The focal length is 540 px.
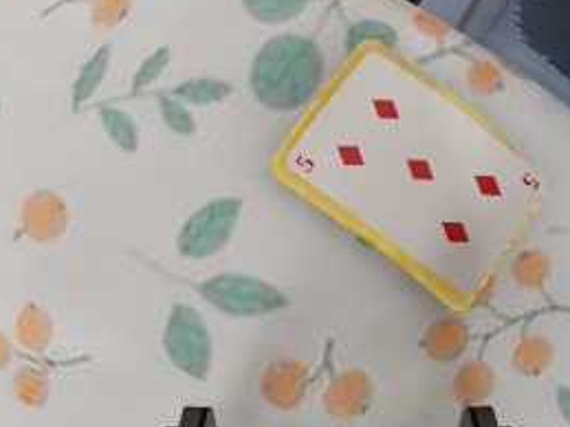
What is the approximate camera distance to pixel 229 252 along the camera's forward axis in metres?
0.228

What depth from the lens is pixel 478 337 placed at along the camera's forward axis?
0.739 ft

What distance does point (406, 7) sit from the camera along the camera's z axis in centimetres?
22.6

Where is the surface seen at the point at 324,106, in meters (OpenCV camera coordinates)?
(0.014, -0.040, 0.197)

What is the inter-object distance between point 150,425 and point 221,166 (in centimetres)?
12.2

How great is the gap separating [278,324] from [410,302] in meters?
0.058

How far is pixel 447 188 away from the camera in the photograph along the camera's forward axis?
19.1 centimetres

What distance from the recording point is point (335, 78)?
0.201 metres

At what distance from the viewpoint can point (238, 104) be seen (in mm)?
228

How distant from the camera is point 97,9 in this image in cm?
22.9

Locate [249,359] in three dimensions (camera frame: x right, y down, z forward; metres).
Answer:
(-0.016, 0.064, 0.227)

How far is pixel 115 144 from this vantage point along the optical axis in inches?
9.00

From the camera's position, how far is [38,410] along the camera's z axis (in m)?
0.229

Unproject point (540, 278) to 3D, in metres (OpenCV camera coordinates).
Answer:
(0.117, 0.026, 0.224)

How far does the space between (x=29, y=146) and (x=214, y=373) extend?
0.135 m
